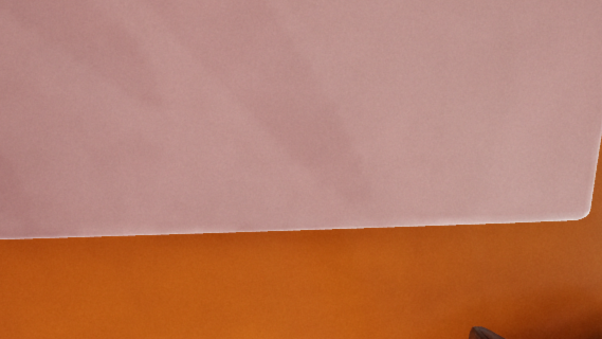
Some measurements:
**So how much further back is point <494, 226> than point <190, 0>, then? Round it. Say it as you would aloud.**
seven centimetres

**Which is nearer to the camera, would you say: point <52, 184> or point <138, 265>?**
point <52, 184>

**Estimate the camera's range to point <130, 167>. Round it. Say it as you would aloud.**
nine centimetres

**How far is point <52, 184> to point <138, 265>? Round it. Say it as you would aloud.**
six centimetres

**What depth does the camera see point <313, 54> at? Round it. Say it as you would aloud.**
nine centimetres

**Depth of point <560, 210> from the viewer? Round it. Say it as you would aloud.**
ten centimetres

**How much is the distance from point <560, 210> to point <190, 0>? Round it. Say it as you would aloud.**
eleven centimetres

